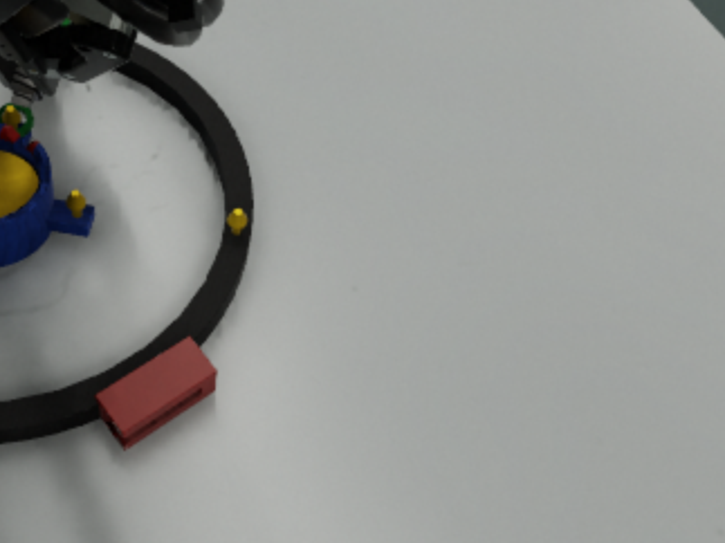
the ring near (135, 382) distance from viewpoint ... 0.38 m
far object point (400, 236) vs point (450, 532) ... Point (400, 236)
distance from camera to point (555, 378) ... 0.44 m
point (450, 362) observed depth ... 0.43 m
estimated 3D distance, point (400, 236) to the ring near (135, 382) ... 0.15 m
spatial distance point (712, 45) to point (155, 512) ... 0.42 m
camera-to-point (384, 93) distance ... 0.51 m
